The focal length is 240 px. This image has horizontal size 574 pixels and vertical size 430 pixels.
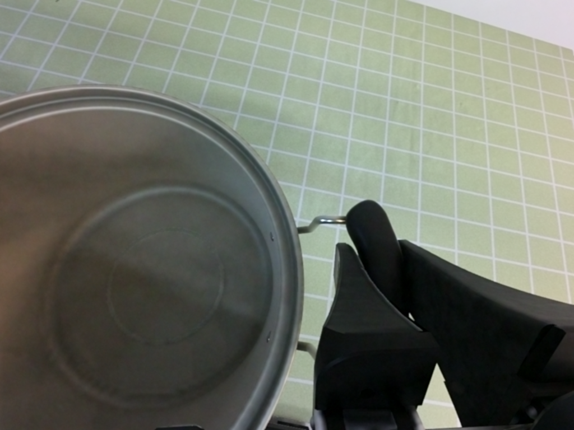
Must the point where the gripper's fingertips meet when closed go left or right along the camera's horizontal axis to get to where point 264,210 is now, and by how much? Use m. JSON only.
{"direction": "left", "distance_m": 0.056}

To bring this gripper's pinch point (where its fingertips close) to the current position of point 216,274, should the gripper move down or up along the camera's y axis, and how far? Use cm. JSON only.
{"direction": "down", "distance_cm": 3.8}

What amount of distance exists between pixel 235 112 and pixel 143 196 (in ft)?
0.482

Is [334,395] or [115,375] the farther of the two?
[115,375]

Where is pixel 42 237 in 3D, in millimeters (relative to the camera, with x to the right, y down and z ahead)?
(-207, 19, 206)

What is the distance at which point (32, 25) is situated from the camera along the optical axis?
30.4 cm

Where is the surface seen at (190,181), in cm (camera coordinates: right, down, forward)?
(-9.9, -3.4, 25.2)

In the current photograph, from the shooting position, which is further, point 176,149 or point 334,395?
point 176,149

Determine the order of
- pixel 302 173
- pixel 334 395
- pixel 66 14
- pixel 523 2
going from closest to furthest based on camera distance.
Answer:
pixel 334 395
pixel 302 173
pixel 66 14
pixel 523 2

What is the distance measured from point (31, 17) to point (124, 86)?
32.8cm

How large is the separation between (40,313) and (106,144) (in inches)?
6.35

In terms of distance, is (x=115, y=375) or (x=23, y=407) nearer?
(x=23, y=407)

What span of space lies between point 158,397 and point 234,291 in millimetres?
104

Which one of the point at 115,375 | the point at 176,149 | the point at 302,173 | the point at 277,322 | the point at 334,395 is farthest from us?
the point at 302,173

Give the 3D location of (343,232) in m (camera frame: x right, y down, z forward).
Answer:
(0.064, 0.020, 0.278)

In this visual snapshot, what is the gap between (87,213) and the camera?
23.6 centimetres

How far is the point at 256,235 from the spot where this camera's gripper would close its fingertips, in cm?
14.9

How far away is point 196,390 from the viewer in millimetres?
211

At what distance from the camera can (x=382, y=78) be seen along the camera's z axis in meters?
0.345

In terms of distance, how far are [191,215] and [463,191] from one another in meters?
0.331

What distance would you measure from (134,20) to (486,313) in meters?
0.462

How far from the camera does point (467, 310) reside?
2.96 inches

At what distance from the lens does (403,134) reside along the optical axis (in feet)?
1.060

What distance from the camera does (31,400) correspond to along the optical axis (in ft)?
0.550

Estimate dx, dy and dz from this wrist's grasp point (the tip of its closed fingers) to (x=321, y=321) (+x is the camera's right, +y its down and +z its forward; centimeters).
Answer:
(-0.6, 8.8, 12.7)

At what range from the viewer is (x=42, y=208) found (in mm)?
195

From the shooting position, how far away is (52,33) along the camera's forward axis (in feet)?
0.999
